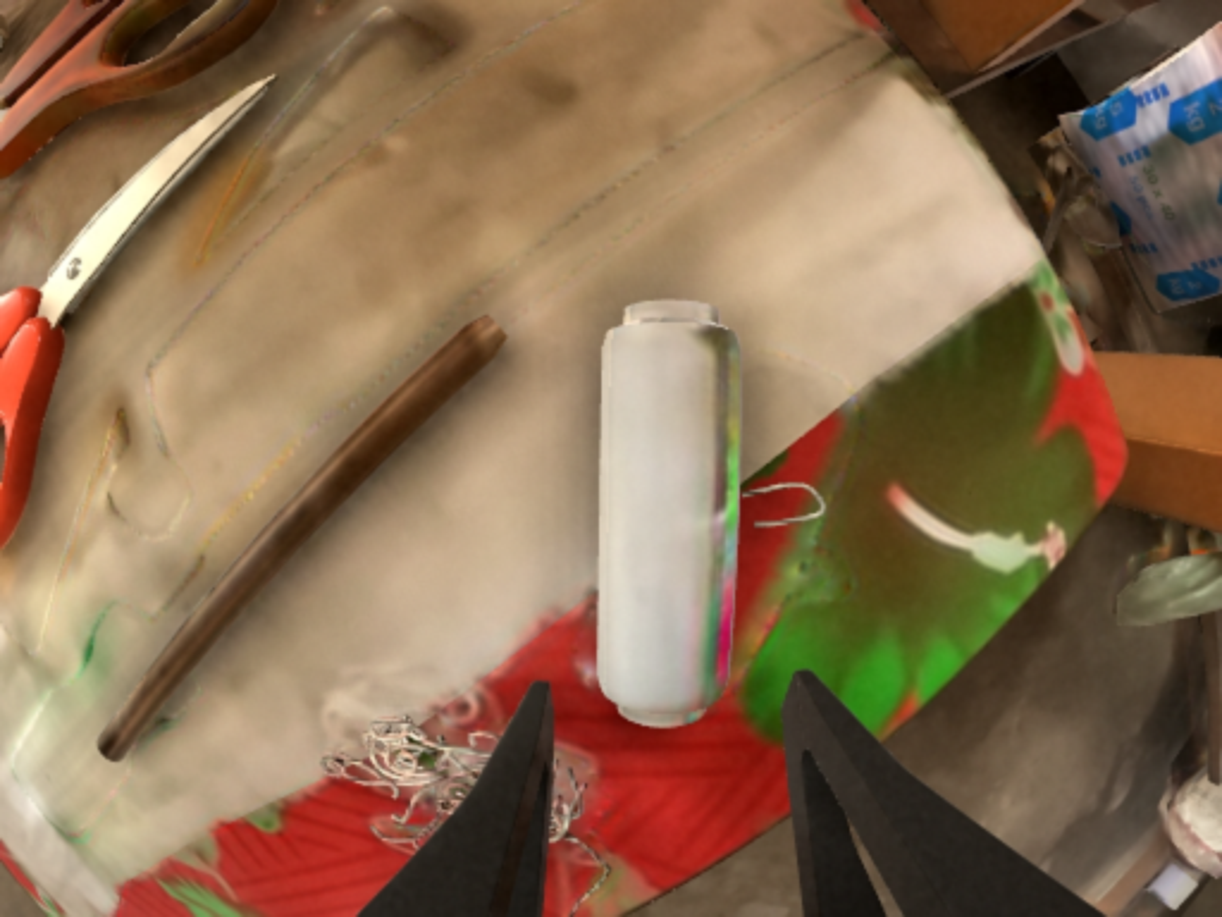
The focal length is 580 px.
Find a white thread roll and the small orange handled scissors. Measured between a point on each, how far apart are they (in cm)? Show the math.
White thread roll: at (679, 614), depth ≈ 9.4 cm
Small orange handled scissors: at (108, 230), depth ≈ 9.5 cm
Offset in the image plane ≈ 15.6 cm
Depth offset = 9.5 - 9.4 = 0.1 cm
Total distance = √(offset in the image plane² + depth offset²) = √(15.6² + 0.1²) = 15.6 cm
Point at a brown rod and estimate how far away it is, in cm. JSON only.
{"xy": [261, 567], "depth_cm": 10.1}
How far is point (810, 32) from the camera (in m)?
0.118
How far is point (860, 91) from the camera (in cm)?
12.0
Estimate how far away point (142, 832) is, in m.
0.105
